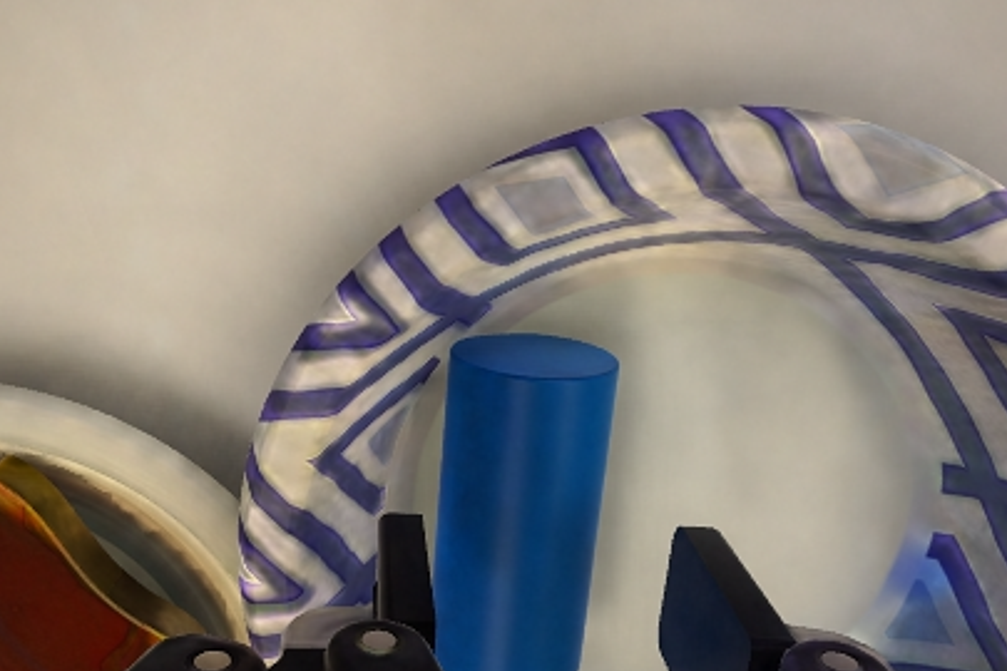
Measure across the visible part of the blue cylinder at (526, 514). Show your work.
Actual size ~ 2.8 cm
Opposite edges: (437, 503), (599, 524)
Size in pixels = sqrt((599 - 437)**2 + (524 - 503)**2) = 163 px
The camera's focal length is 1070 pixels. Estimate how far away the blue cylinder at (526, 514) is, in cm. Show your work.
Distance = focal length * actual size / size in pixels = 1070 * 2.8 / 163 = 18.4 cm
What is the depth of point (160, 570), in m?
0.22
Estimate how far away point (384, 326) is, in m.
0.17
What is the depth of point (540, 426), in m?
0.17
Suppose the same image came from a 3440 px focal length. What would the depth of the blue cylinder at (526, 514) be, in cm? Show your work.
Distance = focal length * actual size / size in pixels = 3440 * 2.8 / 163 = 59.1 cm
